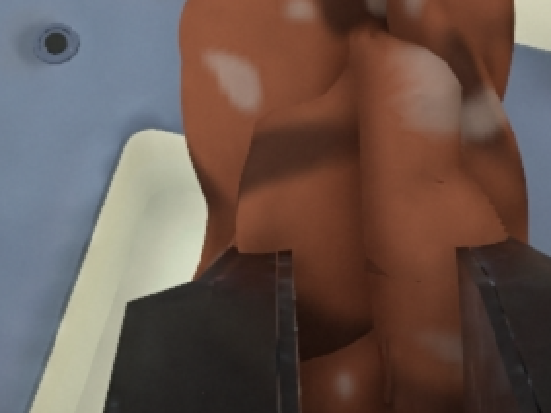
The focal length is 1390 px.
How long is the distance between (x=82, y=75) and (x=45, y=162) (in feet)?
0.048

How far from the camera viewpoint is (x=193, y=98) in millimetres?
124

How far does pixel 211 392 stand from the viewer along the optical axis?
0.089 m

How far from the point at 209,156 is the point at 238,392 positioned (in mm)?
39

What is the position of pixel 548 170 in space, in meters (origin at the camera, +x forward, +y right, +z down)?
(0.193, 0.038, -0.005)

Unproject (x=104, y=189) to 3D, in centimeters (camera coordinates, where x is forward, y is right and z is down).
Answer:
(19.4, -2.4, -0.2)

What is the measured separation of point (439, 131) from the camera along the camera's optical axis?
119 mm

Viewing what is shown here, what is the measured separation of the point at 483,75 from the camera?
4.96 inches

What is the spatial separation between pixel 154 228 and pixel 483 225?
9.6 centimetres

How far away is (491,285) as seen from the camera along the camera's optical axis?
0.103 metres

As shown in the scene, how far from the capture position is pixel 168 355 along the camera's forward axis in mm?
95

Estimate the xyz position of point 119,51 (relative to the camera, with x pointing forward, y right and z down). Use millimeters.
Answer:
(202, -23, -22)

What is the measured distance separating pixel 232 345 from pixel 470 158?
36 millimetres

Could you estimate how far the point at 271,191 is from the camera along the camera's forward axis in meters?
0.117

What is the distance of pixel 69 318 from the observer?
0.189 meters

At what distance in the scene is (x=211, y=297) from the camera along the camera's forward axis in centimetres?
10.3
